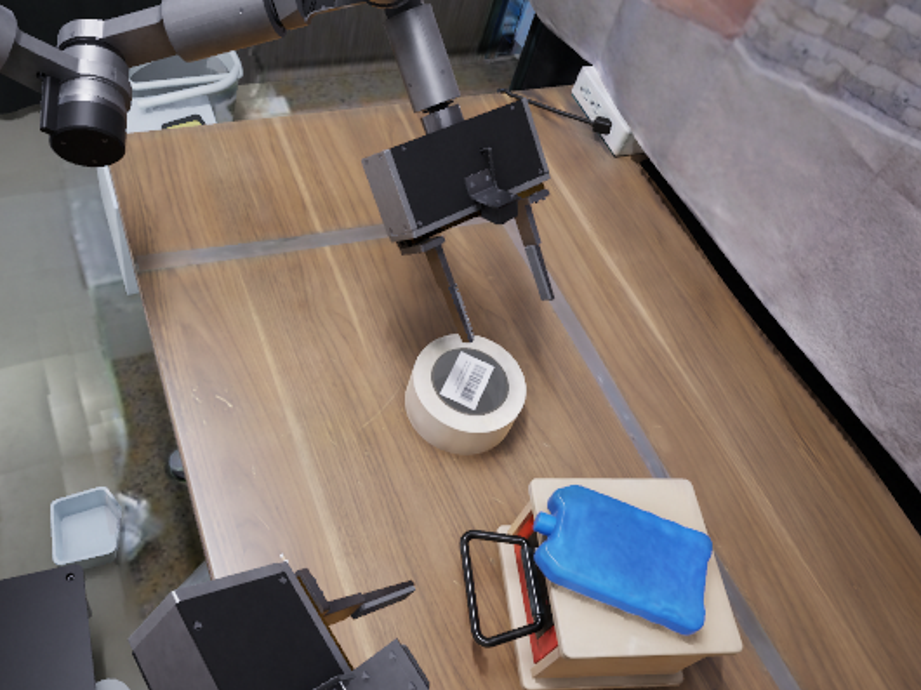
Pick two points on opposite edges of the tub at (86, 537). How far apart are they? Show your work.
Physical span ≈ 13.2 cm
Edge pixels: (52, 527), (121, 527)
Apparent span = 121 - 52 = 69 px
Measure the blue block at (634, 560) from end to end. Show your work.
Physical span ≈ 14.1 cm
Edge pixels: (533, 521), (705, 588)
Apparent span = √((705 - 533)² + (588 - 521)²) = 185 px
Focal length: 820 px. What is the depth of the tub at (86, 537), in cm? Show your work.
Distance from the camera = focal length · physical span / apparent span = 820 · 13.2 / 69 = 156.9 cm
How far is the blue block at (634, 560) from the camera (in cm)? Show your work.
Distance from the camera = focal length · physical span / apparent span = 820 · 14.1 / 185 = 62.5 cm
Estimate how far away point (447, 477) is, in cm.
82.2
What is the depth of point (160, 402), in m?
1.803
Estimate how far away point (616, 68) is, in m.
1.116
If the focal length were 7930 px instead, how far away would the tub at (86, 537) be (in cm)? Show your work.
Distance from the camera = focal length · physical span / apparent span = 7930 · 13.2 / 69 = 1517.0 cm
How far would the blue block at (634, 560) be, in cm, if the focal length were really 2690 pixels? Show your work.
Distance from the camera = focal length · physical span / apparent span = 2690 · 14.1 / 185 = 205.0 cm
